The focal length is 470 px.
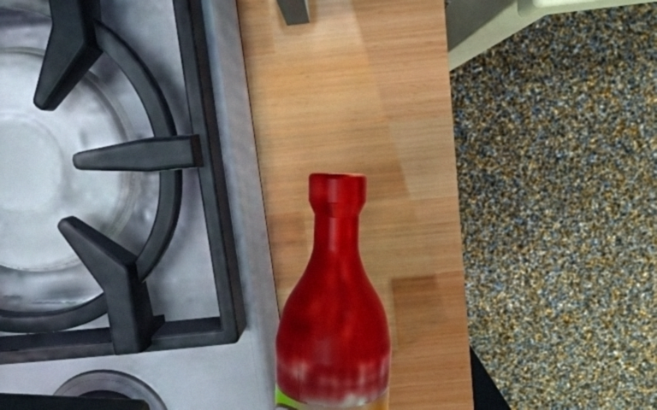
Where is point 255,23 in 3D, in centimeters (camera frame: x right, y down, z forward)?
(-2.6, -6.5, 16.7)

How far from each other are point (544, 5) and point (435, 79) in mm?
74

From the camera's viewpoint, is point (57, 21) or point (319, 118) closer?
point (57, 21)

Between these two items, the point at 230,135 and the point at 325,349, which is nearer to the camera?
the point at 325,349

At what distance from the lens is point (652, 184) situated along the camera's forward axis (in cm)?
69.9

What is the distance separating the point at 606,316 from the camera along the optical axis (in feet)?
2.394

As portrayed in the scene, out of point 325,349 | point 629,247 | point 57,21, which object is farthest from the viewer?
point 629,247

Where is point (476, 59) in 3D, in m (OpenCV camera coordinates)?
(0.215, -0.212, 0.677)

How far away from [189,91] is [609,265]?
0.754m

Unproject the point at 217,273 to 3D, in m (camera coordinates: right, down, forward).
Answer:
(-0.037, 0.023, 0.156)

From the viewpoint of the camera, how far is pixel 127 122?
0.526ft

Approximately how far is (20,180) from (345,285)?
11.7 cm

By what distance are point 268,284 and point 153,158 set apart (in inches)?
2.46

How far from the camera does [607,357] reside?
739mm

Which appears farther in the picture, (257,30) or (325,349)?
(257,30)

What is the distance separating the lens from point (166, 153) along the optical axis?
14.2 cm

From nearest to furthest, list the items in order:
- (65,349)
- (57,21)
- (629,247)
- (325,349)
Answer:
(325,349) < (57,21) < (65,349) < (629,247)

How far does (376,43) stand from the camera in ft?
0.550

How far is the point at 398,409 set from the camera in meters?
0.188

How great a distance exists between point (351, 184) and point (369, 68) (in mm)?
66

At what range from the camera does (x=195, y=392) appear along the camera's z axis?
0.575 ft

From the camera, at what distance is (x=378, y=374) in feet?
0.395

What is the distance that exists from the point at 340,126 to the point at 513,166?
0.594 metres
